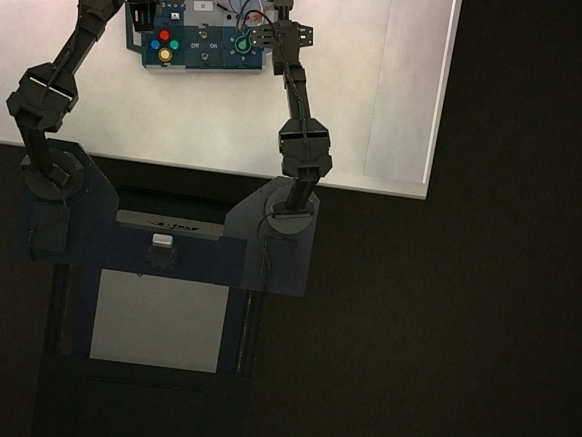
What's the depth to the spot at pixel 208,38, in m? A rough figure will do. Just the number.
1.6
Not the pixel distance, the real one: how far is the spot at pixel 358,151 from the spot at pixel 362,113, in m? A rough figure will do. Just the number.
0.1
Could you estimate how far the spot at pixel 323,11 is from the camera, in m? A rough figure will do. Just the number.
1.7
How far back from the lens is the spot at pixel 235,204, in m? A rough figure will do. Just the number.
2.2
